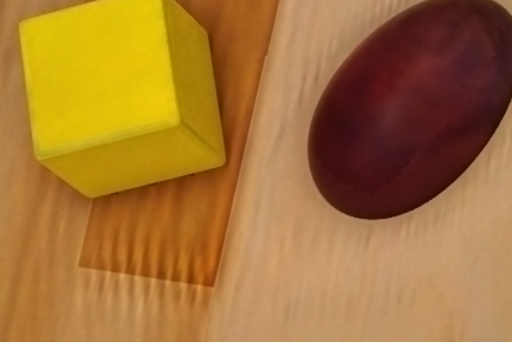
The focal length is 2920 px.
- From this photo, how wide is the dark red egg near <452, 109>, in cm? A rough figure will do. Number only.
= 3
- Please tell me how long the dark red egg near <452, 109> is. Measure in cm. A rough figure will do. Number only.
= 5
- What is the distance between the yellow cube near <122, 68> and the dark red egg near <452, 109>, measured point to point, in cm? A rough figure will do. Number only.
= 6
